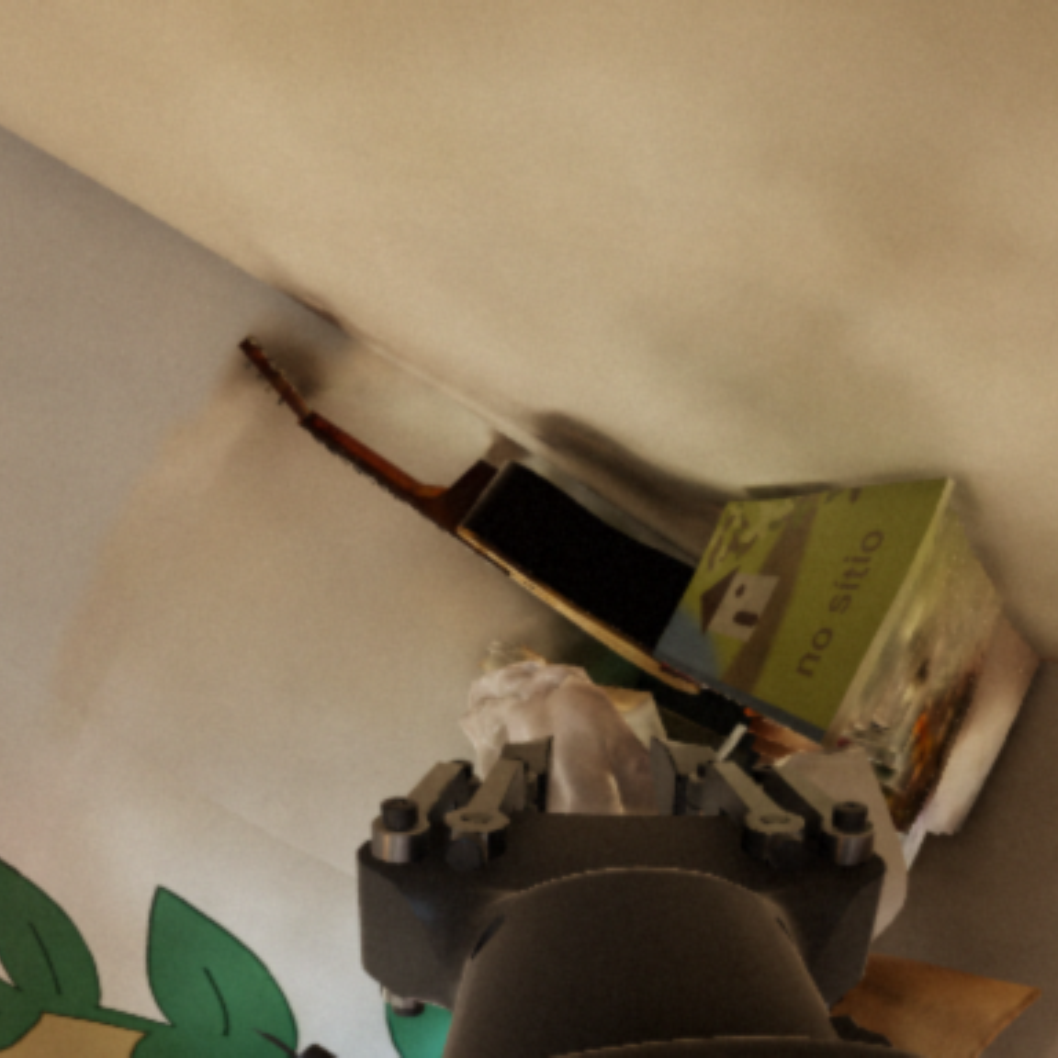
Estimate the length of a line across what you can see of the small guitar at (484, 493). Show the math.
Real size ≈ 8.0 cm
Edge pixels: (454, 539), (507, 460)
Size in the image = √((507 − 454)² + (539 − 460)²) = 95 px
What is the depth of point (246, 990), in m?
0.65
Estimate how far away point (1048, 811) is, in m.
0.34
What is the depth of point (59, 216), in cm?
61.7
